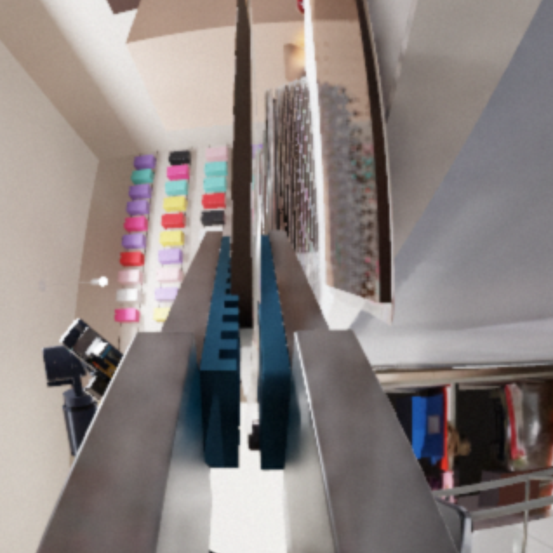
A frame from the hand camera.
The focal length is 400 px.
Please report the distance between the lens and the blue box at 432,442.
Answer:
about 113cm
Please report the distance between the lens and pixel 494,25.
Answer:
about 6cm
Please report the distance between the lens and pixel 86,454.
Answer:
about 2cm
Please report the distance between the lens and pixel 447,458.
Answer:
about 108cm
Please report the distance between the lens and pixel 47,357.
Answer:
about 63cm
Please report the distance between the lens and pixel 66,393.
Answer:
about 67cm
